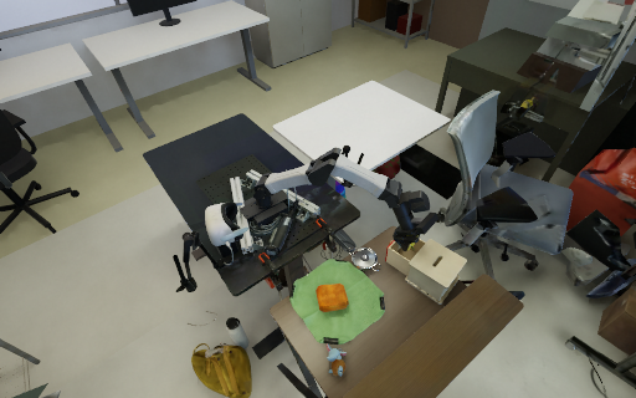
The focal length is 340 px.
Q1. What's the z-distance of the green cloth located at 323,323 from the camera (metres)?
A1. Roughly 1.16 meters.

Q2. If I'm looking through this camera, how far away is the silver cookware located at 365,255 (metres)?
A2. The silver cookware located at 365,255 sits about 1.30 meters away.

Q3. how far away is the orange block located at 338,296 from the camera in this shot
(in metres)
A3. About 1.18 meters from the camera.

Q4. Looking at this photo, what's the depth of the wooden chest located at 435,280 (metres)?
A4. 1.14 meters or so.

